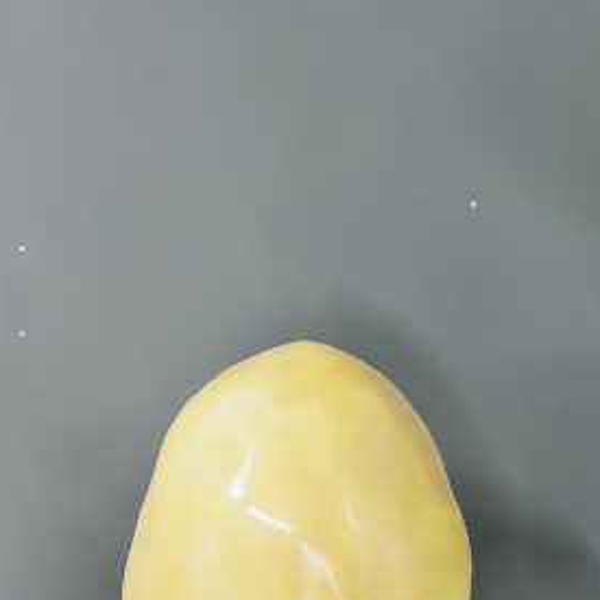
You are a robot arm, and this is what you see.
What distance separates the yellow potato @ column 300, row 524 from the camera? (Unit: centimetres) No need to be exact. Somewhere near 18 centimeters.
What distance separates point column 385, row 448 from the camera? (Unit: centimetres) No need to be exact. Somewhere near 19 centimeters.
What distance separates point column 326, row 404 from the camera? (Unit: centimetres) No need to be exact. Somewhere near 18 centimeters.
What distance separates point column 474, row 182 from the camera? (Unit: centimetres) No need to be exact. Somewhere near 28 centimeters.
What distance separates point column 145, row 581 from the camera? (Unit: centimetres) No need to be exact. Somewhere near 19 centimeters.
